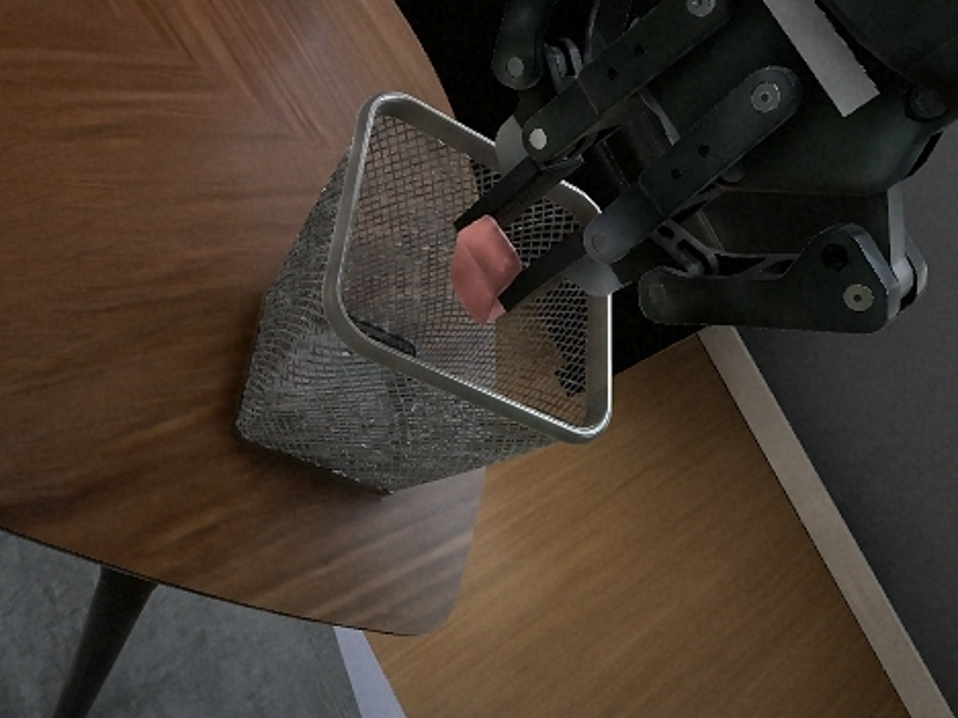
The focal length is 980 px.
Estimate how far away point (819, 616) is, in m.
1.962
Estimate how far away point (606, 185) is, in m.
1.617
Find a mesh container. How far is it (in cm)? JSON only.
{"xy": [359, 414], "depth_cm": 30.4}
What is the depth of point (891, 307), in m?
0.206
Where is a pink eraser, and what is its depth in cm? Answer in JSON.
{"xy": [480, 279], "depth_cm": 28.4}
